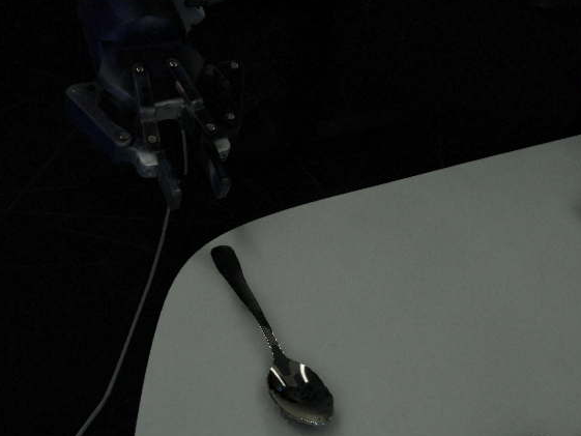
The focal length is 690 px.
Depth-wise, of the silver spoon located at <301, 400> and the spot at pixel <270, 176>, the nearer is the silver spoon located at <301, 400>.
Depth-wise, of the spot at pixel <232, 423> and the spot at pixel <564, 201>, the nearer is the spot at pixel <232, 423>.
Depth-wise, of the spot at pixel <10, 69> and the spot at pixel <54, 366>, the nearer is the spot at pixel <54, 366>.
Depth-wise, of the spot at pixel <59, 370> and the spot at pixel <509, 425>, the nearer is the spot at pixel <509, 425>.
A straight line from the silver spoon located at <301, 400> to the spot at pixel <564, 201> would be 32.7 cm long.
